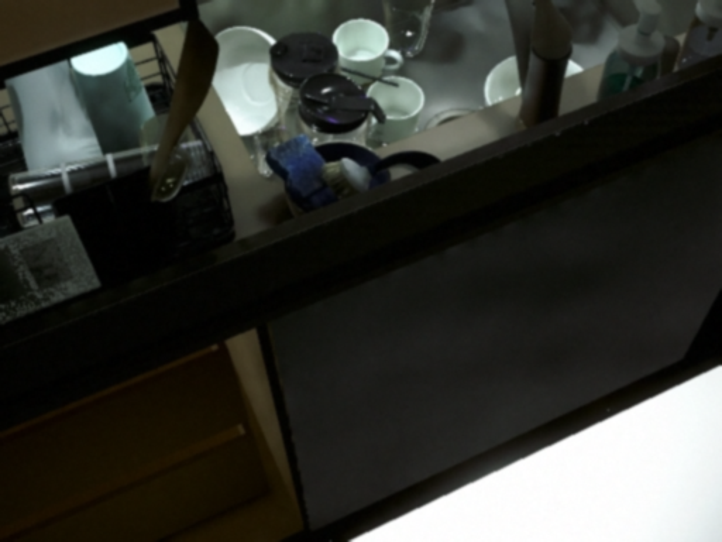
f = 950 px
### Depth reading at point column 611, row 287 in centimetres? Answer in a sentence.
The camera is 152.2 cm from point column 611, row 287.

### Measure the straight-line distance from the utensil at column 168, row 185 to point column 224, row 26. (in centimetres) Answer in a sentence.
It comes to 57.3 cm.

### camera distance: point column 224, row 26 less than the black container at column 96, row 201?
no

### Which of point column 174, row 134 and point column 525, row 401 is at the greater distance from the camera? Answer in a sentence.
Point column 525, row 401, it's more distant.

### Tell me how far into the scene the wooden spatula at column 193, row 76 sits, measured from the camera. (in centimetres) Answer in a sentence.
The camera is 99.5 cm from the wooden spatula at column 193, row 76.

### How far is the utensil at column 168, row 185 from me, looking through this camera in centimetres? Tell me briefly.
About 100.9 cm from the camera.

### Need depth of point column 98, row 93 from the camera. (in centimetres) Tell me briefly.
About 114.0 cm from the camera.

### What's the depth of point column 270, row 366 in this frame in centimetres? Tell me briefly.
125.1 cm from the camera.

